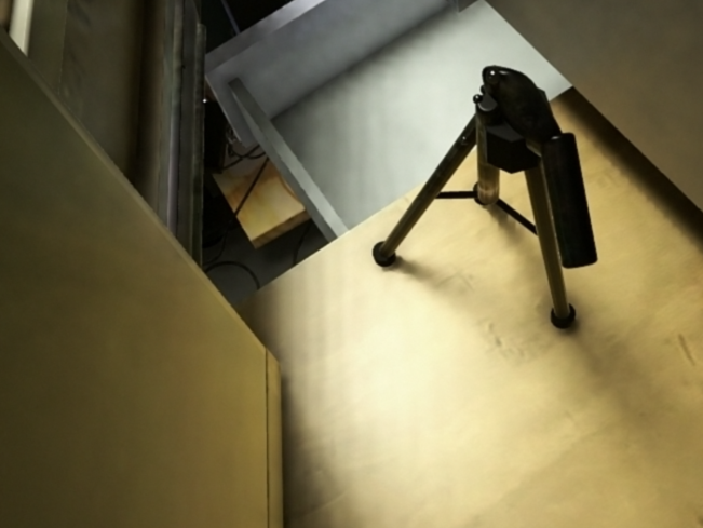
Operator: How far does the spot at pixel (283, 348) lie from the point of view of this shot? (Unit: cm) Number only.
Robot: 61.5
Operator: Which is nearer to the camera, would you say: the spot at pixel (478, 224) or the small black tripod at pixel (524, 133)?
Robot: small black tripod at pixel (524, 133)
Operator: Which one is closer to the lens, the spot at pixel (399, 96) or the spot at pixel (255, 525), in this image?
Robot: spot at pixel (255, 525)
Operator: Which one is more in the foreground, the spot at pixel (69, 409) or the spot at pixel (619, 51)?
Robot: spot at pixel (69, 409)
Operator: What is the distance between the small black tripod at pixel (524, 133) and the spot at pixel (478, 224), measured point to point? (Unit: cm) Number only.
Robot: 21.7
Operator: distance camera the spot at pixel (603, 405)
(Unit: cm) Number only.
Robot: 56.5
